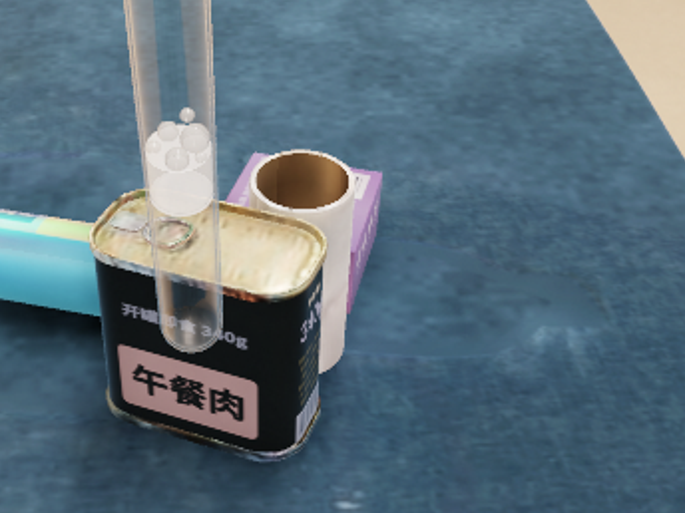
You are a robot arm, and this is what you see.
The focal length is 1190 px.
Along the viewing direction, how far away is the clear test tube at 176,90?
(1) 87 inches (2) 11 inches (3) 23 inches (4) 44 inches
(2)

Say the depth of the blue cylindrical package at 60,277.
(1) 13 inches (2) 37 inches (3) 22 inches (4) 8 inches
(3)

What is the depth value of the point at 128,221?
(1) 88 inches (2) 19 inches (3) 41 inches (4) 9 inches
(2)

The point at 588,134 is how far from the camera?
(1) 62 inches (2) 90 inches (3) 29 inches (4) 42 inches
(3)

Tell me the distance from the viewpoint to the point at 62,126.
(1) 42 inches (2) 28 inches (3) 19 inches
(2)

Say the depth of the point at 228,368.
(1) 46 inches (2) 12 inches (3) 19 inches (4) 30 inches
(3)

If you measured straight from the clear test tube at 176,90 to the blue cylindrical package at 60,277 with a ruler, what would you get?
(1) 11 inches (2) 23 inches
(1)

